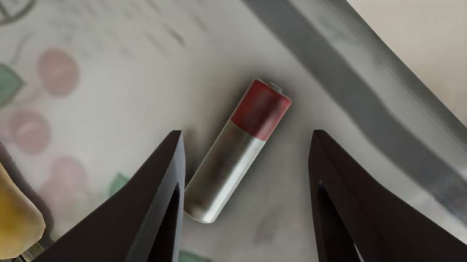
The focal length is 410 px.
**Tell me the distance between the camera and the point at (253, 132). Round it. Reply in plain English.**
The point at (253, 132) sits about 13cm away.

